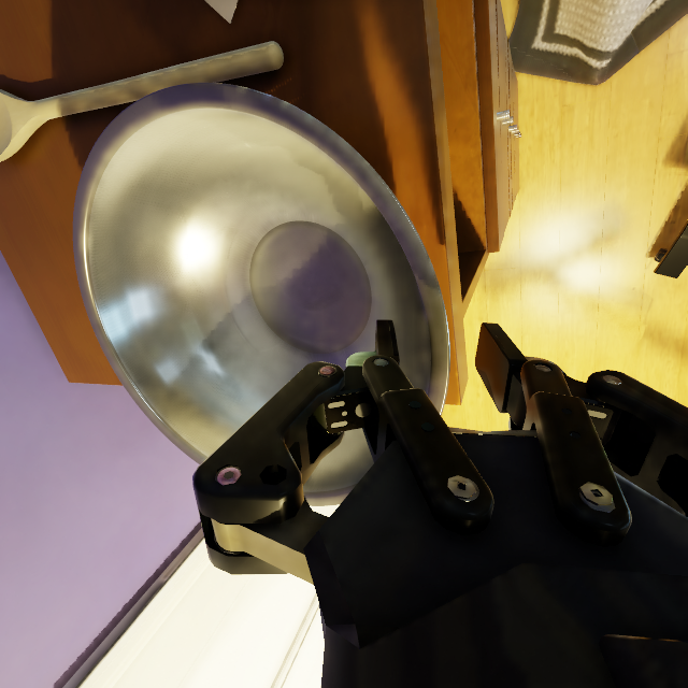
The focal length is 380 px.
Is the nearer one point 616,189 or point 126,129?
point 126,129

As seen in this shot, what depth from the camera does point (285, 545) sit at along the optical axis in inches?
3.03

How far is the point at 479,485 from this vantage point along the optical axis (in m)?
0.074

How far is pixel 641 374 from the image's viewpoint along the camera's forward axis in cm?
154.1

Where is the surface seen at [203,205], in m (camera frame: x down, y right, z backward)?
(-0.078, -0.079, -0.215)

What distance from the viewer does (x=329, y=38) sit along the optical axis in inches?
6.90

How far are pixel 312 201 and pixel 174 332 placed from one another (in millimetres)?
123

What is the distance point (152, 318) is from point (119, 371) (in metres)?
0.037

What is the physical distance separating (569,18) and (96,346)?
5.092 feet

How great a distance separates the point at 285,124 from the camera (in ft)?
0.409

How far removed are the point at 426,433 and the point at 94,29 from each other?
11.53 inches

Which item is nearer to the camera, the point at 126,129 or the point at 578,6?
the point at 126,129

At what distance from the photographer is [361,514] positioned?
0.250ft

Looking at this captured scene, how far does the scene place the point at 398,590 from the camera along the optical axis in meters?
0.062

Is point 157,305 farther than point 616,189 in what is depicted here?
No

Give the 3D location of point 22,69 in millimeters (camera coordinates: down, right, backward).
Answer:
(-183, -215, -255)

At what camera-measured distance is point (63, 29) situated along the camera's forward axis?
229 mm

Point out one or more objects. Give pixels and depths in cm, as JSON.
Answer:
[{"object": "cabinet drawer", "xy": [490, 87], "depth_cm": 47.1}, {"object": "light wooden spoon", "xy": [19, 118], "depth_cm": 25.9}]
